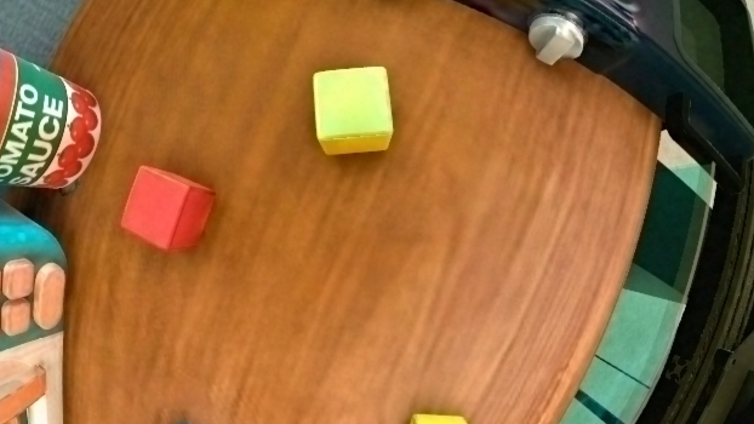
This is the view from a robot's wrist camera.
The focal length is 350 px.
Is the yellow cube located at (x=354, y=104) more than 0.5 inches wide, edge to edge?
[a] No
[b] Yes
[b] Yes
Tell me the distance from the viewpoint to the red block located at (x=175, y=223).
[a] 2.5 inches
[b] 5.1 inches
[b] 5.1 inches
